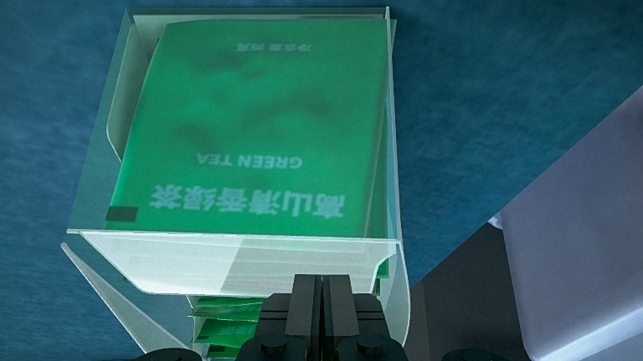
Which is the far one, the surface at (568,289) or the surface at (488,203)?
Answer:
the surface at (568,289)
The surface at (45,280) is how far from the camera (mm)? Say it as you would aloud.
Answer:
four hundred twenty-eight millimetres
Tell me the distance from the viewpoint to the surface at (532,357). In mm, please. Say it as you would aloud.
Answer:
five hundred fifty-three millimetres
Which sits in front relative to the camera, the surface at (618,221) or the surface at (513,276)?
Answer:
the surface at (618,221)
